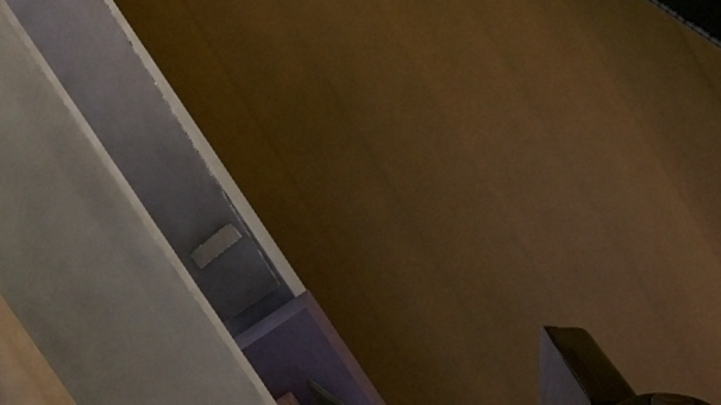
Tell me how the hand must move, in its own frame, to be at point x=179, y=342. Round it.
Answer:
Left: 0.05 meters, down: 0.08 meters, forward: 0.29 meters
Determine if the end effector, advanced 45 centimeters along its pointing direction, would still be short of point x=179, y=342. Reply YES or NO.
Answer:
NO
